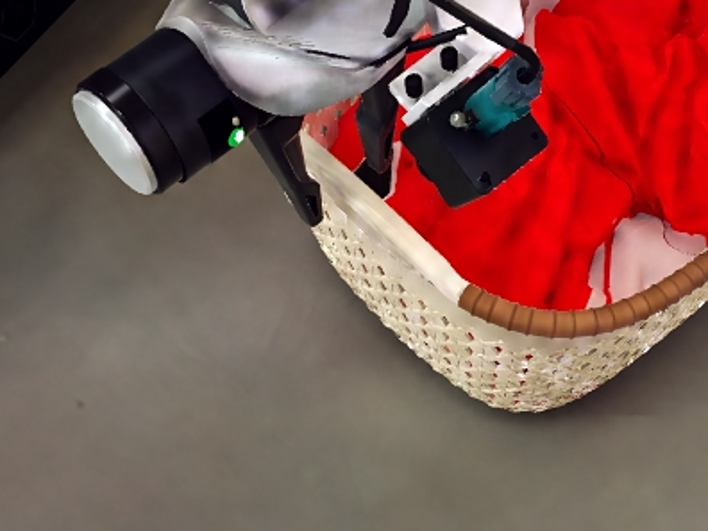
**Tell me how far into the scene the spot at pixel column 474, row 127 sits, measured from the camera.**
~0.353 m

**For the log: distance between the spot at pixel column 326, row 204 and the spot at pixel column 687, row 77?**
~0.198 m

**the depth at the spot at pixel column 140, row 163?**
~0.362 m

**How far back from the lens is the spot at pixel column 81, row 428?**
~0.610 m

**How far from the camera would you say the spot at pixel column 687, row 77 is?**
~0.595 m

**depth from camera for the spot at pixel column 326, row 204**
~0.536 m

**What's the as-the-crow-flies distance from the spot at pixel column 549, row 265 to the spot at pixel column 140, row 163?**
~0.258 m

